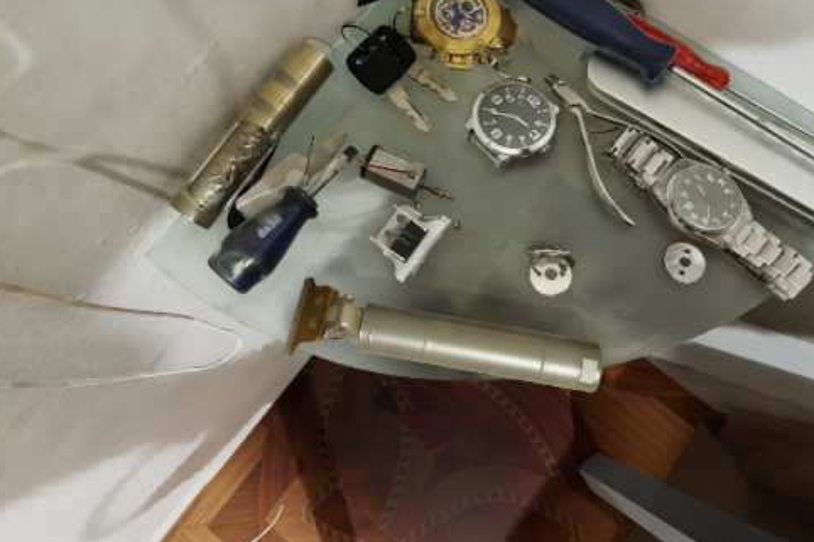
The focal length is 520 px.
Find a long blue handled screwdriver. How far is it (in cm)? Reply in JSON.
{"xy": [596, 10], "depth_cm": 26.7}
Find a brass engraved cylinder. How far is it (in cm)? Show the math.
Position in the image: (277, 103)
Edges: (188, 217), (320, 52)
Size in the image = √((320 - 188)² + (217 - 52)²) = 211 px
Real size ≈ 10.6 cm
Depth = focal length · real size / size in the image = 520 · 10.6 / 211 = 26.1 cm
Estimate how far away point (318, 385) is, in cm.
93.7
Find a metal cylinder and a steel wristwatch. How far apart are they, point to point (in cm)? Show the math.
Metal cylinder: at (380, 338), depth ≈ 23.3 cm
Steel wristwatch: at (698, 211), depth ≈ 25.9 cm
Gap in the image plane ≈ 16.7 cm
Depth gap = 25.9 - 23.3 = 2.6 cm
Total distance = √(gap in the image plane² + depth gap²) = √(16.7² + 2.6²) = 16.9 cm
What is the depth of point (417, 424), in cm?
92.4
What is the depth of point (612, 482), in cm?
75.9
